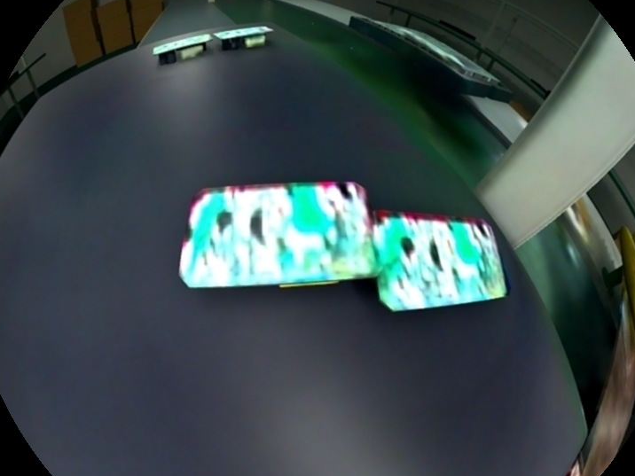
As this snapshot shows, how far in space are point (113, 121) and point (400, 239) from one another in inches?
8.40

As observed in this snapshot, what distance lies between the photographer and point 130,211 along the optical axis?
96 mm

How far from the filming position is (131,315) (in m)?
0.074

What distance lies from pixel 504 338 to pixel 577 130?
0.110 meters

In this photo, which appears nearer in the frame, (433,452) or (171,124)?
(433,452)

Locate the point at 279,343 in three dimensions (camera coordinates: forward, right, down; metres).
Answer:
(0.079, -0.013, 0.036)

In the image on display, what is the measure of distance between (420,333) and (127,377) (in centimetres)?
11.5

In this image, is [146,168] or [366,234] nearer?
[366,234]

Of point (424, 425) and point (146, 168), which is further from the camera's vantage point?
point (146, 168)

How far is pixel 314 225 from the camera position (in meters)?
0.081

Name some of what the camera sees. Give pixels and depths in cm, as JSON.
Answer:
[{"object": "circuit board", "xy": [434, 254], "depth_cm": 8.4}, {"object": "tray", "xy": [419, 58], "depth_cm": 54.4}]

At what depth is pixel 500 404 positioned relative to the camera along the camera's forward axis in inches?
2.83

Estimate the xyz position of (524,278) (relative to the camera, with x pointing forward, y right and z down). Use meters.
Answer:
(0.109, 0.123, 0.023)

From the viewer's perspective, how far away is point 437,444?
0.209 ft

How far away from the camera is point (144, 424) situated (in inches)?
2.15

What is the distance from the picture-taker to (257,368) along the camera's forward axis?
0.243 ft

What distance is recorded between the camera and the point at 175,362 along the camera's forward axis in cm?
6.9

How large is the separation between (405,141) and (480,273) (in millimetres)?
104
